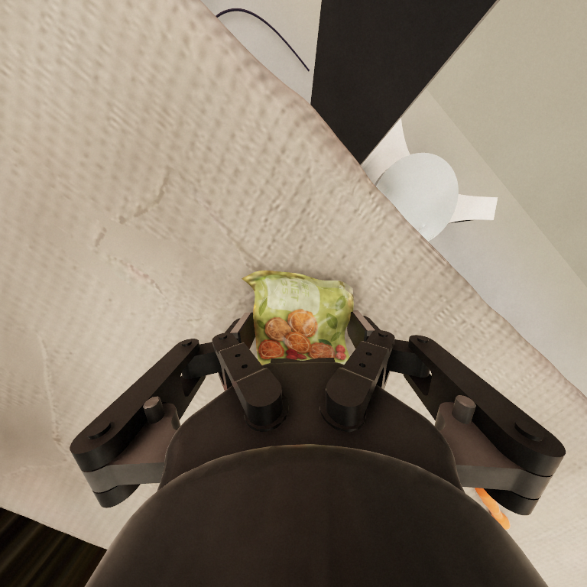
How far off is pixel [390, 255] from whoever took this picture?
14.6 cm

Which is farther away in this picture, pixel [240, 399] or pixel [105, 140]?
pixel [105, 140]

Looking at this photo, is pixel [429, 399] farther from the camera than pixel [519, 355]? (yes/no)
no

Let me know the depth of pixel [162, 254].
14.8 cm

